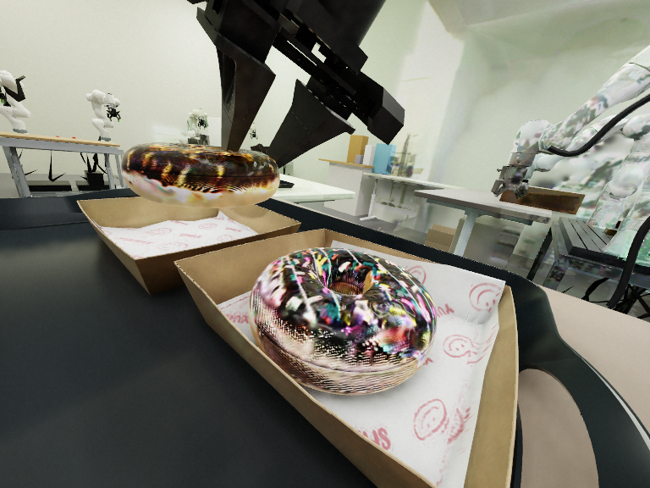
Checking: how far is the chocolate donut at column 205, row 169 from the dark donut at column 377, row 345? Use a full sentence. The chocolate donut at column 205, row 169 and the dark donut at column 377, row 345 are 0.118 meters apart.
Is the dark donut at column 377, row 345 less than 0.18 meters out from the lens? Yes
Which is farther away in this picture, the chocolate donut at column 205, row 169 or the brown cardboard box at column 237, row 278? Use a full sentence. Depth comparison of the chocolate donut at column 205, row 169 and the brown cardboard box at column 237, row 278: the farther is the brown cardboard box.
